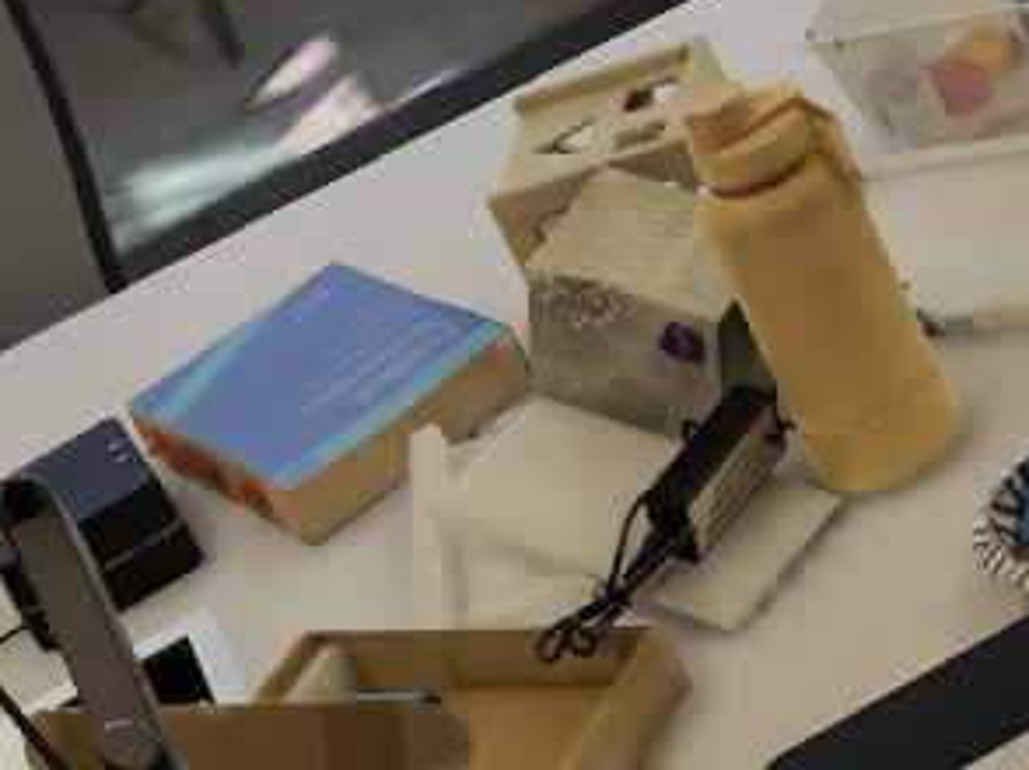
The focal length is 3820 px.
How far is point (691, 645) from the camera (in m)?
2.17
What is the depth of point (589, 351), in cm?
231.3
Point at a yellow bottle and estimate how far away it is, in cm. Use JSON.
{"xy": [820, 267], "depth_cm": 214.9}
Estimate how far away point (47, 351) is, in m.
2.83
